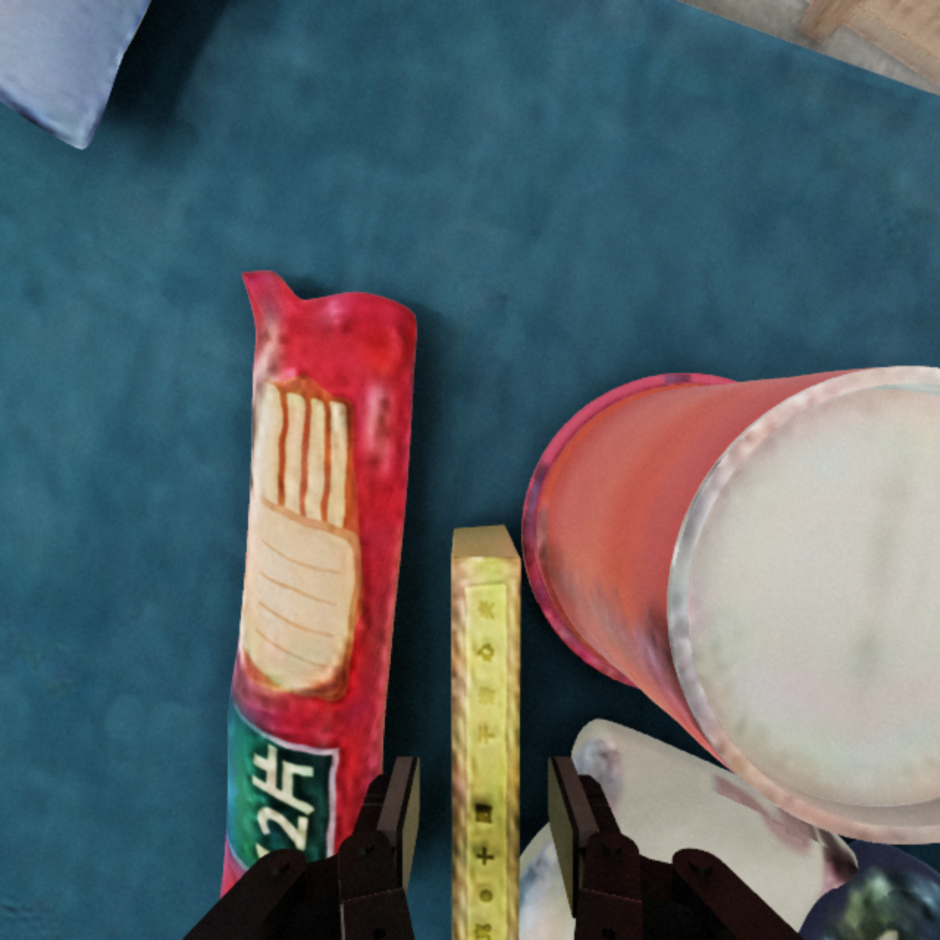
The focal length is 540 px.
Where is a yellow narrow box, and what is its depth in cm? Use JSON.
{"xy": [481, 898], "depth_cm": 15.4}
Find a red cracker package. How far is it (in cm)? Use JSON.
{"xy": [309, 363], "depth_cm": 16.7}
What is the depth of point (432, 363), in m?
0.208
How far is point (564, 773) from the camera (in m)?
0.159
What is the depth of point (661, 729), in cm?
21.0
